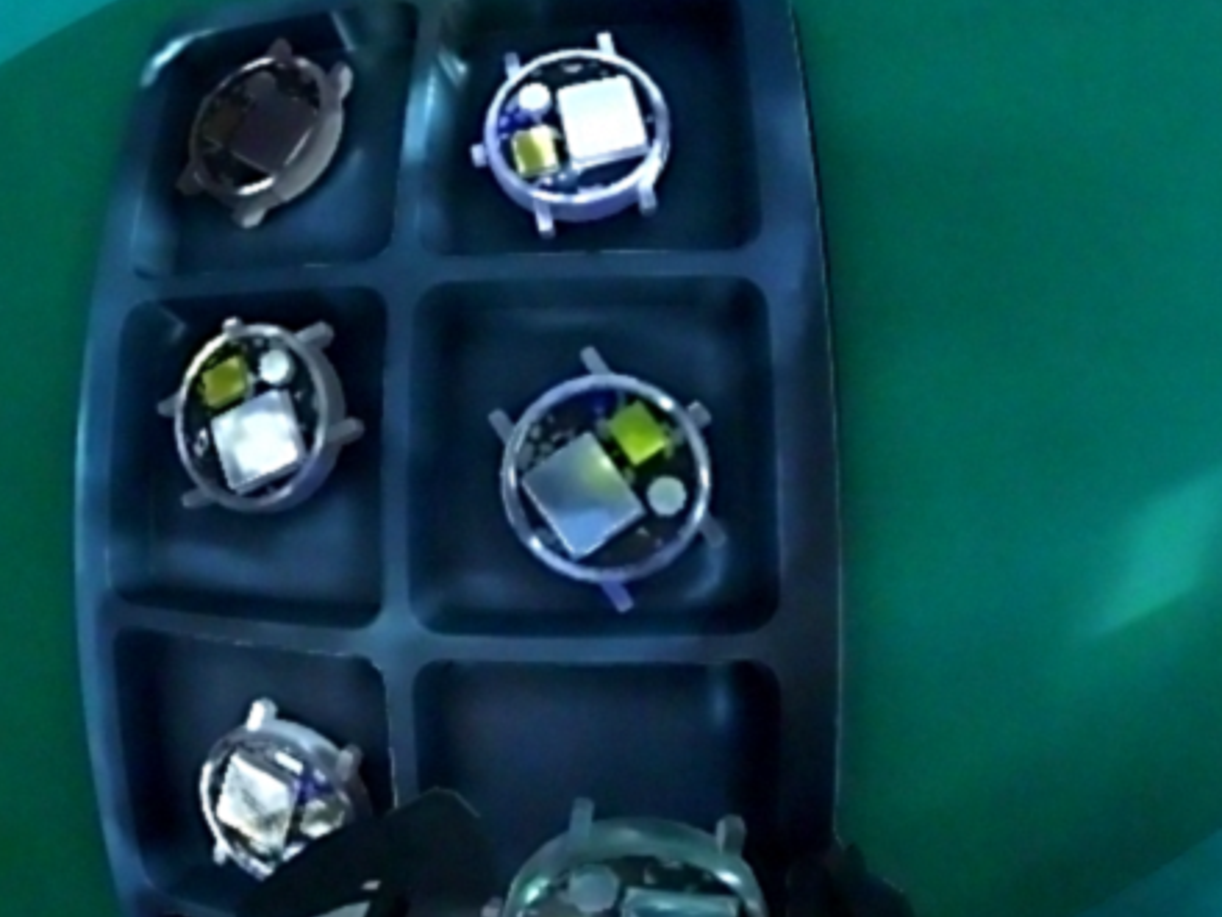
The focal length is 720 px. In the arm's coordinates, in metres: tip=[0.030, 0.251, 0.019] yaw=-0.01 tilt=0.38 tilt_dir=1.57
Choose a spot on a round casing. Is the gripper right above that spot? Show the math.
Round casing: at (276, 148)
Where the gripper would land: (634, 793)
Gap right in the image ≈ -0.074 m
Gap up in the image ≈ 0.128 m
Image right, in the arm's axes = (cos(yaw), sin(yaw)) = (cos(-0.01), sin(-0.01)) = (1.000, -0.010)
Image up, in the arm's axes = (-sin(yaw), cos(yaw)) = (0.010, 1.000)
Move = gap right × image right + gap up × image up = -0.074 × (1.000, -0.010) + 0.128 × (0.010, 1.000) = (-0.073, 0.129) m
Target = tip + move = (0.030, 0.251) + (-0.073, 0.129) = (-0.043, 0.380) m
Length of the move = √((-0.073)² + 0.129²) = 0.148 m
Lined up (within 0.02 m)? 0.148 ≥ 0.02, so no
